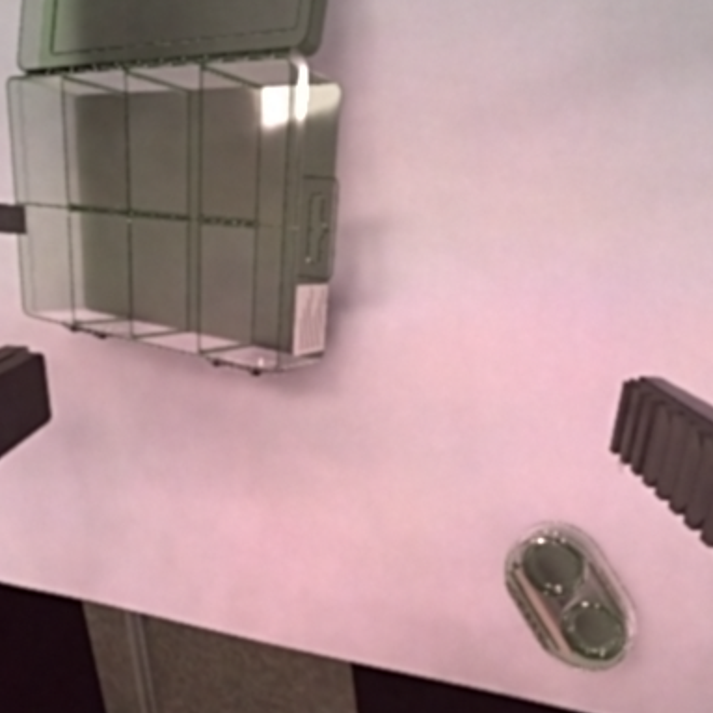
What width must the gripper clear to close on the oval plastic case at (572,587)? It's about 4.3 cm across.
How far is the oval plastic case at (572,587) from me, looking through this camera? The oval plastic case at (572,587) sits about 24.5 cm away.
